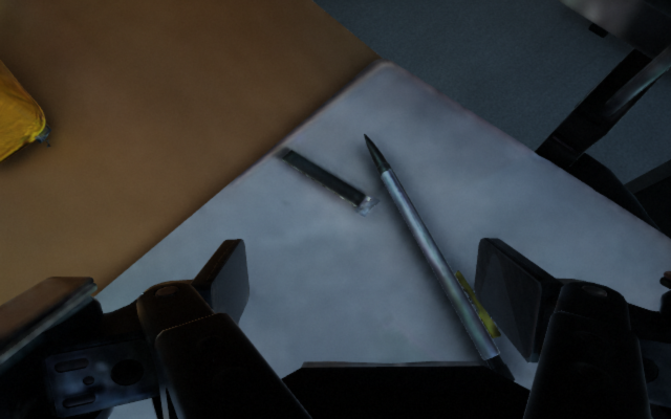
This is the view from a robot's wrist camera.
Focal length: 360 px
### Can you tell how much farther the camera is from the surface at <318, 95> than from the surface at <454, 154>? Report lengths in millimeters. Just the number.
37

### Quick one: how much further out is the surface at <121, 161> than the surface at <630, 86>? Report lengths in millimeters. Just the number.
76

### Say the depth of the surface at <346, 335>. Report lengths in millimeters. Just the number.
173

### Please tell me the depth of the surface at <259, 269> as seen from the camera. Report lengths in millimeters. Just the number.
193

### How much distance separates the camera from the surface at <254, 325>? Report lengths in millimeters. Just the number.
181

